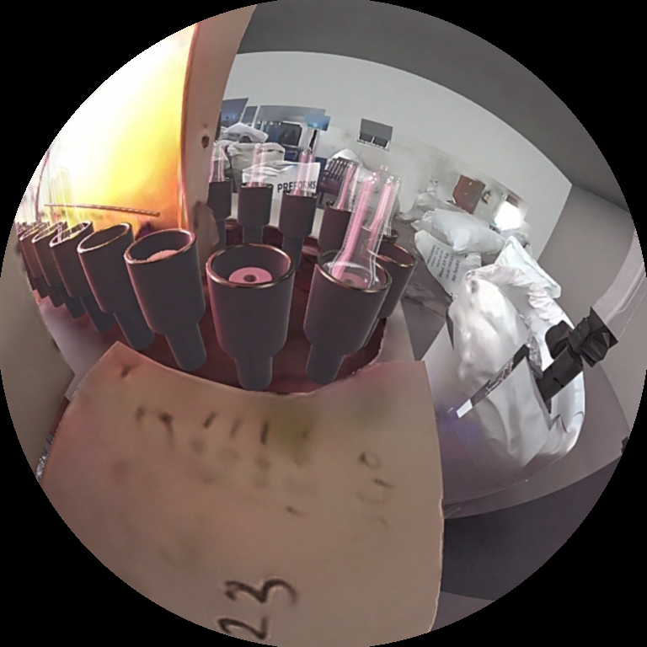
Q: Camera distance of the clear preform seen at column 371, row 204? Roughly is fine.
A: about 8 cm
Q: what depth is the surface at column 184, row 153 at
Roughly is fine.
A: about 10 cm
Q: What's the distance between the holder cup seen at column 347, row 310 and the clear preform seen at column 371, row 204? Roughly is fine.
A: about 5 cm
Q: Estimate the distance between the camera and the holder cup seen at column 347, row 310. Roughly is fine.
A: about 10 cm
Q: The surface at column 154, row 195 is how far from the camera? Roughly is fine.
A: about 12 cm
